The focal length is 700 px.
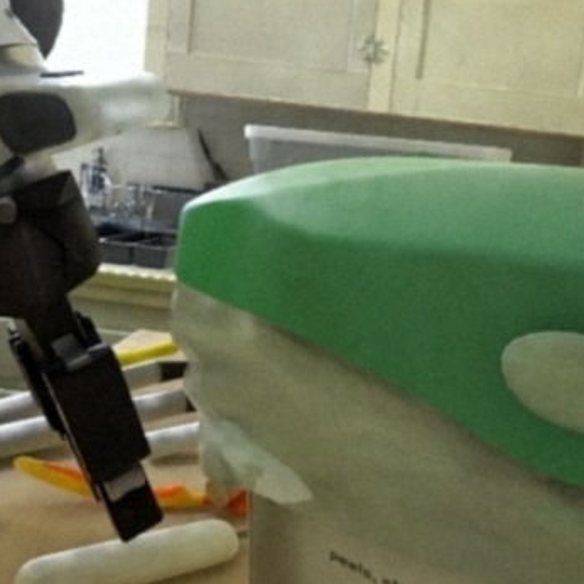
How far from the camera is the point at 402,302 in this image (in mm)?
151

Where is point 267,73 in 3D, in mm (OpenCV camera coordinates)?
(-43, -438, 1392)

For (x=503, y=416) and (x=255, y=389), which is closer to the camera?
(x=503, y=416)

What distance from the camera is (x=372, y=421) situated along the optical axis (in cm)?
16.6

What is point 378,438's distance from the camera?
16.6 cm

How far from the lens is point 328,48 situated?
1.37 m

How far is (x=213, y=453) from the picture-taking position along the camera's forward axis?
0.22 metres

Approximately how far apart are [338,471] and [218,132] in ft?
5.06

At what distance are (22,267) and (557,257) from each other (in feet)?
0.80

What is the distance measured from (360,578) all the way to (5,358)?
1.24 meters

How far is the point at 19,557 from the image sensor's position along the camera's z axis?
1.318 feet

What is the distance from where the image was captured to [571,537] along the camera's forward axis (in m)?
0.14

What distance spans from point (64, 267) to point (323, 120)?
4.464ft

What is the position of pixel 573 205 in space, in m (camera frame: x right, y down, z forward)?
(0.067, -0.021, 0.160)

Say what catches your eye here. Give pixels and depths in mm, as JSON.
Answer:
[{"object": "white handled peeler", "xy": [78, 574], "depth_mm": 365}, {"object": "dish rack", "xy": [164, 205], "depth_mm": 1502}]

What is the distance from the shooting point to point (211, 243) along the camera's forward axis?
20.5 cm
